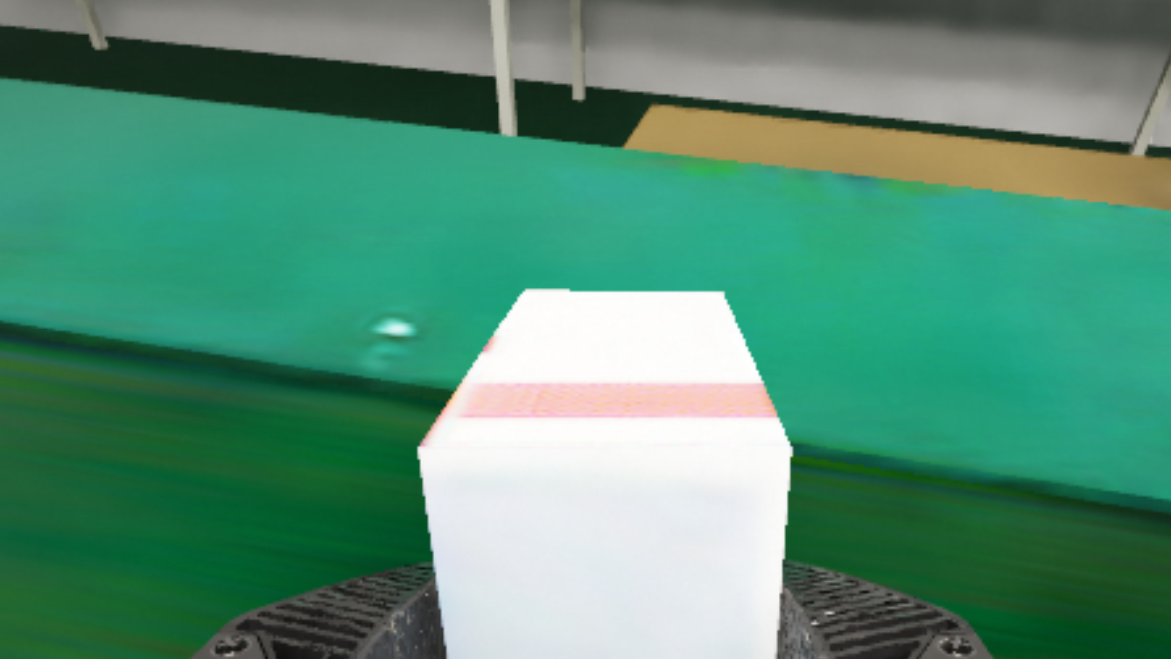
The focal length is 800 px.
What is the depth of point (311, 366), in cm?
42.4
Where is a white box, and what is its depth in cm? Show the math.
Location: (586, 429)
Edges: (444, 640), (776, 640)
Size in the image = 776 - 444 = 332 px
Actual size ≈ 6.0 cm
Depth = focal length * actual size / size in the image = 800 * 6.0 / 332 = 14.5 cm
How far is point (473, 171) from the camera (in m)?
0.641
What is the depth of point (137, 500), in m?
0.354
